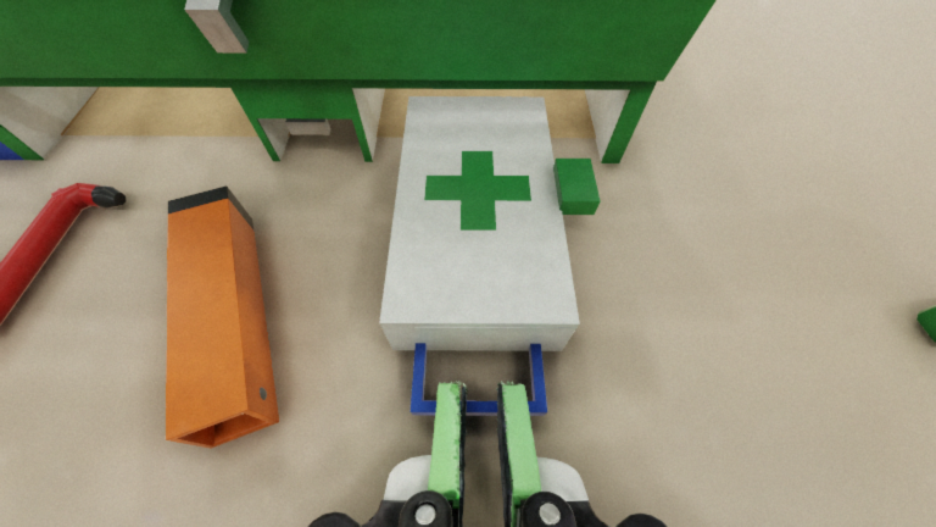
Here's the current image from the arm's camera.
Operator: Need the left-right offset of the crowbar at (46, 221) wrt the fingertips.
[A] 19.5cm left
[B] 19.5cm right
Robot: [A] 19.5cm left
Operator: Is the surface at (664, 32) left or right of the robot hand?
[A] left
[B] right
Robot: [B] right
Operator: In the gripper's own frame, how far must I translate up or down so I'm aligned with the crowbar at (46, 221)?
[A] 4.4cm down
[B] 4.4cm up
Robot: [B] 4.4cm up
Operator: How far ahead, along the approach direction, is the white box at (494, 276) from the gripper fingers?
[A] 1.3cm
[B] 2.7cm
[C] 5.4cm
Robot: [B] 2.7cm
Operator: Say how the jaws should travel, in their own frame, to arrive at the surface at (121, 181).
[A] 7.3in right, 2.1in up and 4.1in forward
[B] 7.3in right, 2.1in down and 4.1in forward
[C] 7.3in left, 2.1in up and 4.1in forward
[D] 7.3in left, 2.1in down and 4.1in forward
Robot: [C] 7.3in left, 2.1in up and 4.1in forward
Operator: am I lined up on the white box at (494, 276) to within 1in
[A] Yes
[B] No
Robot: [B] No
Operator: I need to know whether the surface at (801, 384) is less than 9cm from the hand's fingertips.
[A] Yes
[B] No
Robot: [B] No
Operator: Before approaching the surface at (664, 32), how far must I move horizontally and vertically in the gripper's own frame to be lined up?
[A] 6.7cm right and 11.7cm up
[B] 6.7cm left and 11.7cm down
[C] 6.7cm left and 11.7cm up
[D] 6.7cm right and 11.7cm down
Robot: [A] 6.7cm right and 11.7cm up
